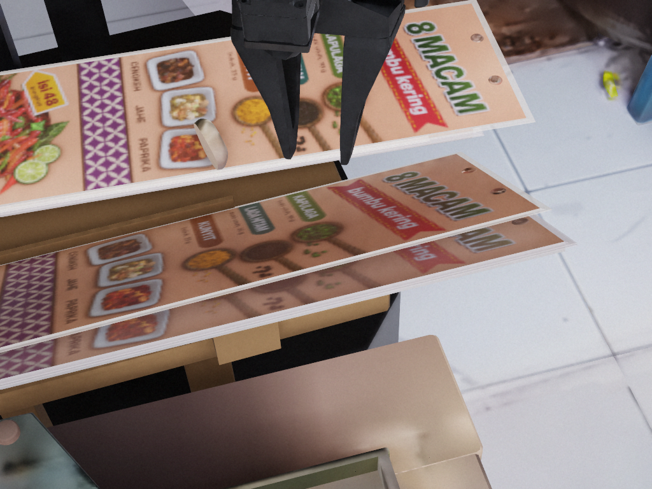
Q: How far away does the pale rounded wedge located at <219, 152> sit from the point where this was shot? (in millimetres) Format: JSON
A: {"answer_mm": 592}
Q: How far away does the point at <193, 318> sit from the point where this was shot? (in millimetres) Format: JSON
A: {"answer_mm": 477}
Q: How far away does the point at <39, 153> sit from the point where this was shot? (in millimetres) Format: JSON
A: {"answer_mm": 628}
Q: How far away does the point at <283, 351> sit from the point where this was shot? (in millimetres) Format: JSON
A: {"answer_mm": 1018}
